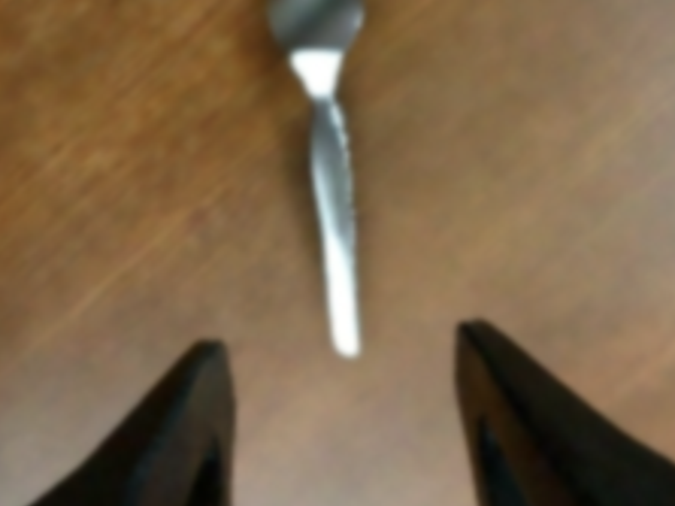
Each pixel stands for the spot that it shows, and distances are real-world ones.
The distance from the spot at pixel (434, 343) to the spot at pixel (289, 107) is 9 centimetres.
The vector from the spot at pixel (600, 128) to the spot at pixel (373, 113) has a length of 7 centimetres.
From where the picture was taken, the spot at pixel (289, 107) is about 19 centimetres away.
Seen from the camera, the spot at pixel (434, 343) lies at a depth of 21 centimetres.
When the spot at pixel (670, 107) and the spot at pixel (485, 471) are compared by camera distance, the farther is the spot at pixel (670, 107).
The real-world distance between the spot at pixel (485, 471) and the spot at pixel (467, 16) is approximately 14 centimetres.
